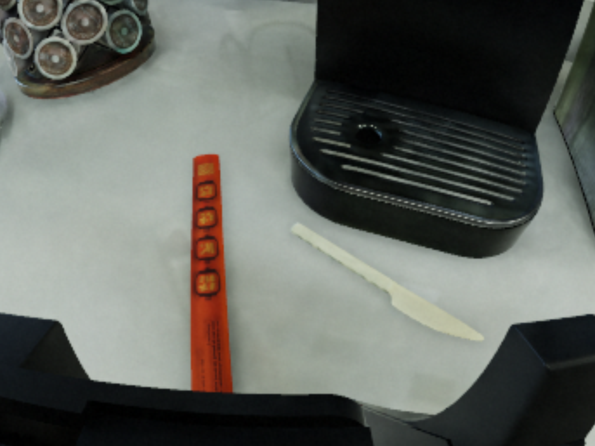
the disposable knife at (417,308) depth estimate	0.253 m
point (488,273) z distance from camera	0.274 m
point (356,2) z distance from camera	0.285 m
